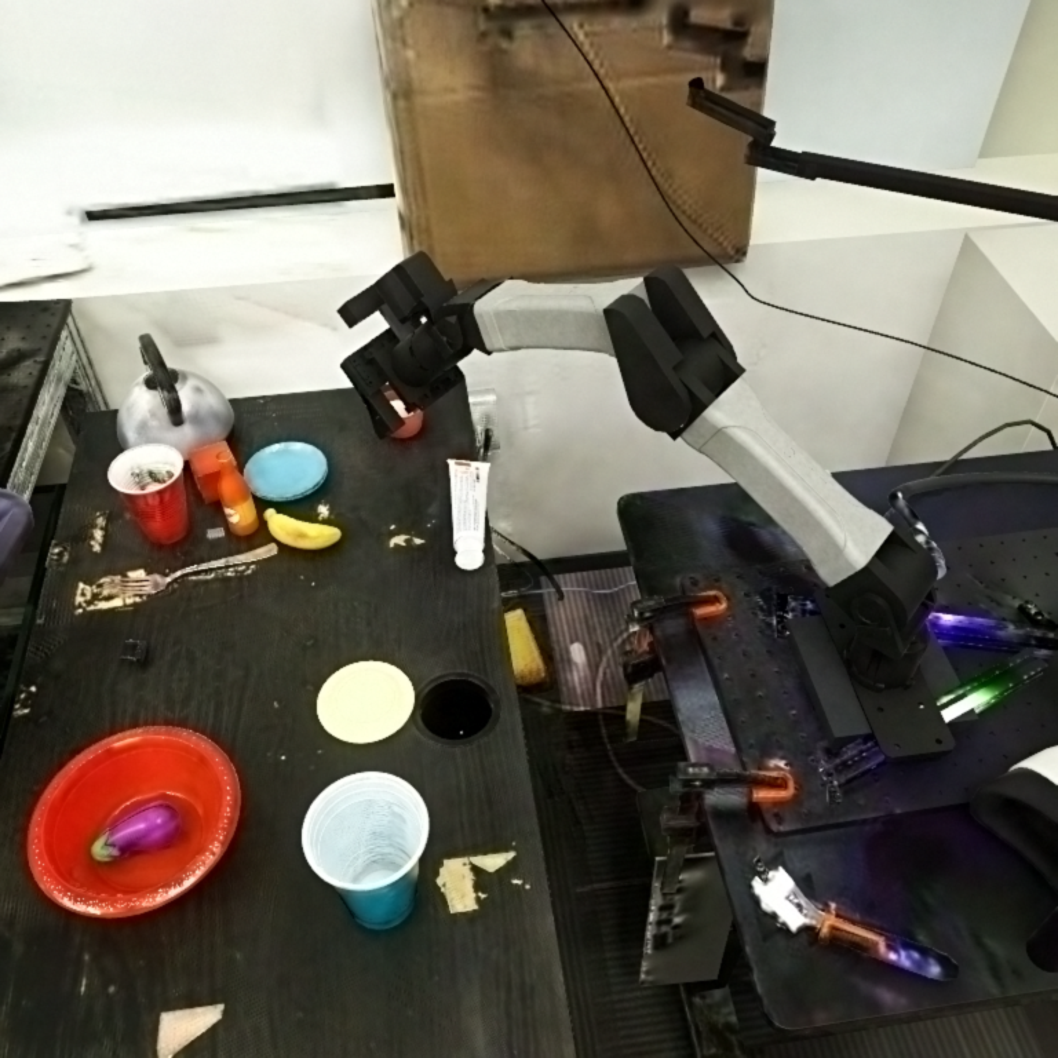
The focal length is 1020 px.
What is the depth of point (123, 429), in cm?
122.0
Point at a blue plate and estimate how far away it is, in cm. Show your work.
Pixel: (288, 477)
Edge pixels: (244, 470), (326, 470)
Apparent size = 326 − 244 = 82 px
Physical size ≈ 9.9 cm
Depth = focal length × physical size ÷ apparent size = 1020 × 9.9 ÷ 82 = 123.1 cm
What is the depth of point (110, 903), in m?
0.821
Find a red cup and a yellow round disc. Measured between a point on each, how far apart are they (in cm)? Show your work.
Red cup: at (157, 524), depth ≈ 112.8 cm
Yellow round disc: at (386, 690), depth ≈ 101.5 cm
Offset in the image plane ≈ 31.7 cm
Depth offset = 112.8 − 101.5 = 11.3 cm
Distance = √(offset in the image plane² + depth offset²) = √(31.7² + 11.3²) = 33.7 cm
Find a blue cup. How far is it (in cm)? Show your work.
Pixel: (372, 868)
Edge pixels: (349, 912), (376, 771)
Apparent size = √((376 − 349)² + (912 − 771)²) = 144 px
Physical size ≈ 12.0 cm
Depth = focal length × physical size ÷ apparent size = 1020 × 12.0 ÷ 144 = 85.0 cm
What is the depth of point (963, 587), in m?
1.086
